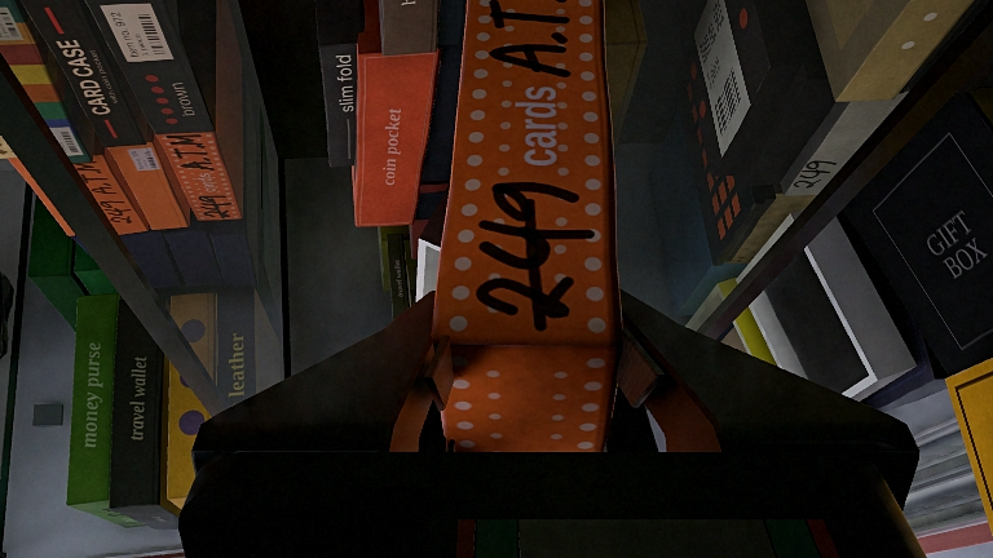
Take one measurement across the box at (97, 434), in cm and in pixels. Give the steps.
Physical size ≈ 14.8 cm
Edge pixels: (83, 296), (106, 520)
Apparent size = √((106 − 83)² + (520 − 296)²) = 225 px
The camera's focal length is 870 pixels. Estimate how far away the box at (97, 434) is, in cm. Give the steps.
Distance from the camera = focal length × physical size ÷ apparent size = 870 × 14.8 ÷ 225 = 57.2 cm
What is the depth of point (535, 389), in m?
0.14
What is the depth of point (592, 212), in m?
0.14
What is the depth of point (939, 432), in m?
0.53
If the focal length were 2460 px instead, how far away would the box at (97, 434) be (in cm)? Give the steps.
Distance from the camera = focal length × physical size ÷ apparent size = 2460 × 14.8 ÷ 225 = 161.8 cm
